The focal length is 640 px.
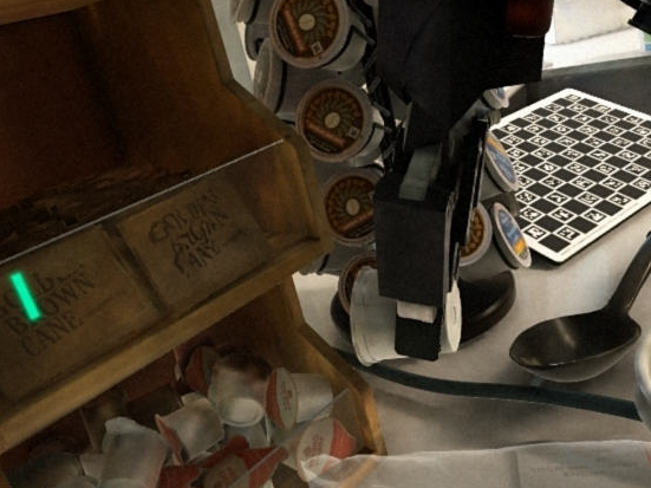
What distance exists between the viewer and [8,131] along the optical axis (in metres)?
0.366

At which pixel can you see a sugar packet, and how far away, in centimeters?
(178, 280), 25.9 centimeters

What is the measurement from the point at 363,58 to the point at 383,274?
0.230 m

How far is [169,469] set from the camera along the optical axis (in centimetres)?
33.5

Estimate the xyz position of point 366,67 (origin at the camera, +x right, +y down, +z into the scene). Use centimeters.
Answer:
(2.6, -11.1, 40.7)

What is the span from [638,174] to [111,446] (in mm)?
527

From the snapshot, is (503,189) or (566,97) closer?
(503,189)

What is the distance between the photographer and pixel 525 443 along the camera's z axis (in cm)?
33.9

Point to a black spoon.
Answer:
(548, 353)

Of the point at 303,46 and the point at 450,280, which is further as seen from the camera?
the point at 303,46

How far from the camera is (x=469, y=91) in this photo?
9.03 inches

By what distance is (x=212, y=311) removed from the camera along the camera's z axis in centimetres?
26.8

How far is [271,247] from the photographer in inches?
11.49

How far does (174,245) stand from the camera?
261 mm

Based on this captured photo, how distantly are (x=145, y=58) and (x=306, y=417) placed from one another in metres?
0.210

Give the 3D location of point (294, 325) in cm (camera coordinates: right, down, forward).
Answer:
(-1.7, 4.5, 35.7)

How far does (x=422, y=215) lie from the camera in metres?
0.220

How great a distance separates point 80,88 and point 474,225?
25.6cm

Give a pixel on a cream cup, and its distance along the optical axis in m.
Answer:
(314, 392), 0.343 m

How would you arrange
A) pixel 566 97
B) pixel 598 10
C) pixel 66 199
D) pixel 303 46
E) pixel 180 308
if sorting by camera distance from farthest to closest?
pixel 598 10
pixel 566 97
pixel 303 46
pixel 66 199
pixel 180 308
